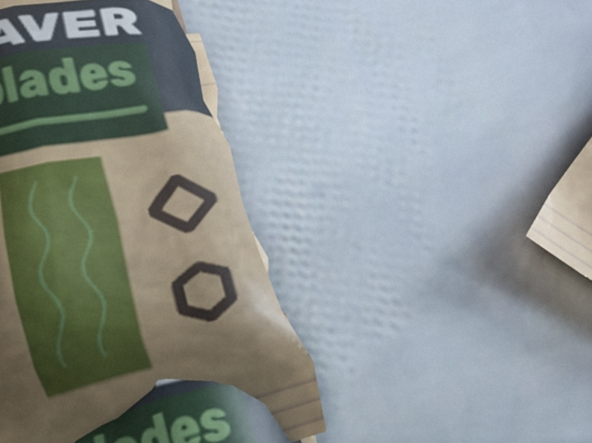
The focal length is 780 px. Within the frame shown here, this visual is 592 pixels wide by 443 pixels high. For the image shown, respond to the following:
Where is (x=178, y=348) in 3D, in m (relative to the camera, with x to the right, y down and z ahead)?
(-0.019, 0.021, 0.127)

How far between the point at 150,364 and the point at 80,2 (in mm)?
69

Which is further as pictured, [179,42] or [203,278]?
[179,42]

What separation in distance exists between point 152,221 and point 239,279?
0.019m

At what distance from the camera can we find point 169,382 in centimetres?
12.8

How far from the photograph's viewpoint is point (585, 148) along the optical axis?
0.159m

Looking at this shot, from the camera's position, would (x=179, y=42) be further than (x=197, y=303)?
Yes

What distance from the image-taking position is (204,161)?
14.0cm

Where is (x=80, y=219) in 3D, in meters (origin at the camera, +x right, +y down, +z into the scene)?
(-0.036, 0.000, 0.132)

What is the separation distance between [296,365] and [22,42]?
75mm

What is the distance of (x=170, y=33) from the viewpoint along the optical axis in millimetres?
151

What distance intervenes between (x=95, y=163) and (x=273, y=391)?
1.95 inches

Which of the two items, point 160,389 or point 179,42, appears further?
point 179,42

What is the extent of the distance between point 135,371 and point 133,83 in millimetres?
52

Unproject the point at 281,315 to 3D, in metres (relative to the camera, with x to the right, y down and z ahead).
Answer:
(-0.002, 0.016, 0.132)

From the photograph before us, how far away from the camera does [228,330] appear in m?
0.128

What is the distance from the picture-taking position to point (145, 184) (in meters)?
0.137

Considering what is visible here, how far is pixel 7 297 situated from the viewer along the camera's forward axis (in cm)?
12.3

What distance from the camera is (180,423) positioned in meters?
0.126

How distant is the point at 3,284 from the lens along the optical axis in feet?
0.406

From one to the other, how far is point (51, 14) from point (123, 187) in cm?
3.6
